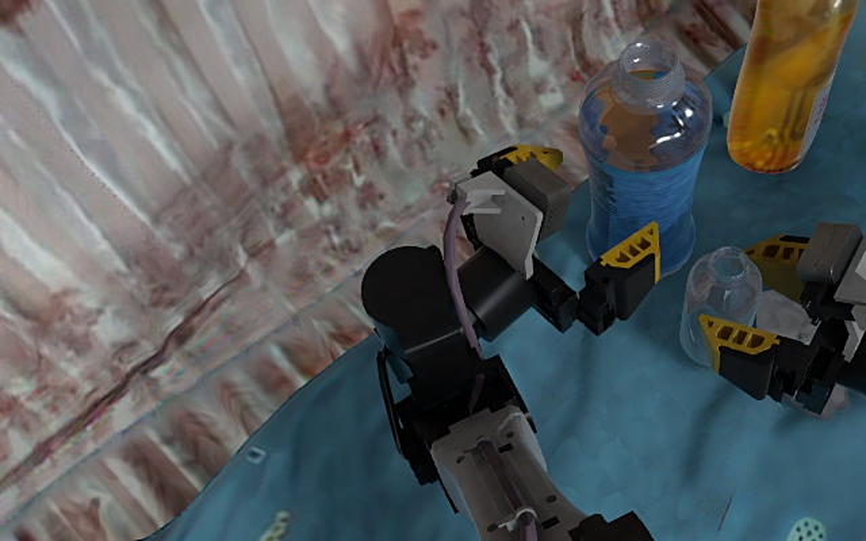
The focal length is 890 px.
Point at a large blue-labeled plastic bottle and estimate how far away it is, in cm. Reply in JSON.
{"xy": [639, 154], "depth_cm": 58.7}
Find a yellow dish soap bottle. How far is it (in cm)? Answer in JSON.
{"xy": [773, 129], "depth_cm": 72.2}
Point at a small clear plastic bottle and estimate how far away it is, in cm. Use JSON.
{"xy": [740, 284], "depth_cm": 61.1}
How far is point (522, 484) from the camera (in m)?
0.456
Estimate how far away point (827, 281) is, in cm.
54.1
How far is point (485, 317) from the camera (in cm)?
61.8
